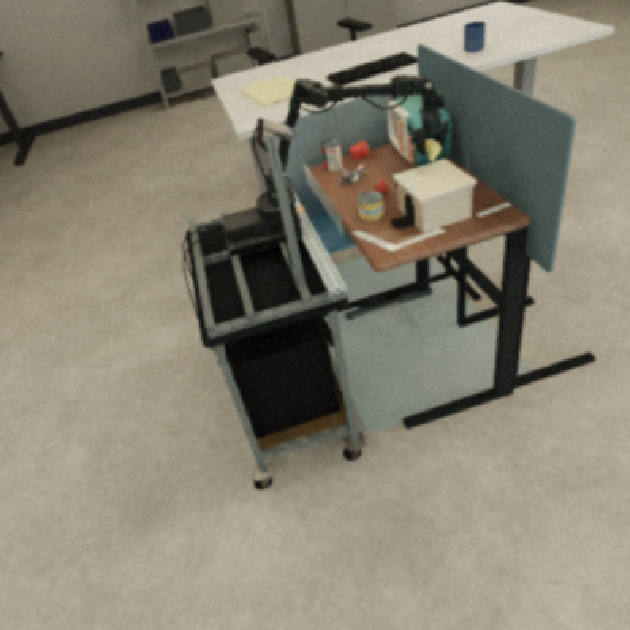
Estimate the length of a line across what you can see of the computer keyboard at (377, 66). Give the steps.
Actual size ≈ 35.7 cm
Endpoints: (331, 81), (414, 56)
Size in pixels = √((414 - 331)² + (81 - 56)²) = 87 px
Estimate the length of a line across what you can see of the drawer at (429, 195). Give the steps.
Actual size ≈ 18.0 cm
Endpoints: (397, 194), (471, 197)
Size in pixels = √((471 - 397)² + (197 - 194)²) = 74 px
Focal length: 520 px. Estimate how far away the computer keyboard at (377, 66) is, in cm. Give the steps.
Distance = focal length · actual size / size in pixels = 520 · 35.7 / 87 = 213.4 cm
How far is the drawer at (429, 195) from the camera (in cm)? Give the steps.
Distance = focal length · actual size / size in pixels = 520 · 18.0 / 74 = 126.5 cm
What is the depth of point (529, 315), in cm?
187.2
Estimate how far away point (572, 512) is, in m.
1.324
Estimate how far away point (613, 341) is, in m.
1.715
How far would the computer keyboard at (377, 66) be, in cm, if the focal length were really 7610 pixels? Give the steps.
Distance = focal length · actual size / size in pixels = 7610 · 35.7 / 87 = 3122.7 cm
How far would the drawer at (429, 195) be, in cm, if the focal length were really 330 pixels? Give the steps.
Distance = focal length · actual size / size in pixels = 330 · 18.0 / 74 = 80.3 cm
